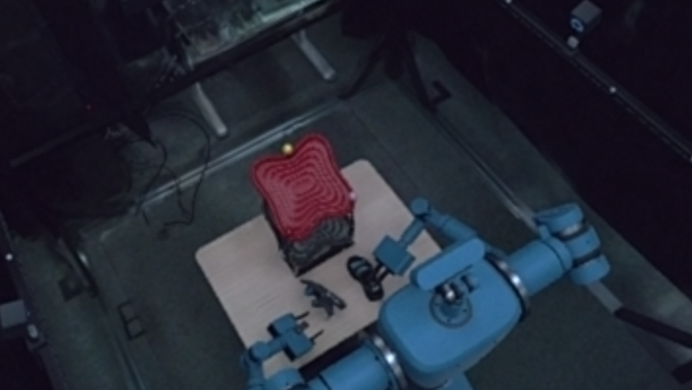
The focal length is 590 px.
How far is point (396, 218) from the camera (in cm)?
228.5
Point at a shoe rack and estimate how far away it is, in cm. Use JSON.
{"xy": [310, 218], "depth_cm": 195.3}
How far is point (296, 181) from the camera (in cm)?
195.5
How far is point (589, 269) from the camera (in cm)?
139.5
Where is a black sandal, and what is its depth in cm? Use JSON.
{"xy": [373, 294], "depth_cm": 211.0}
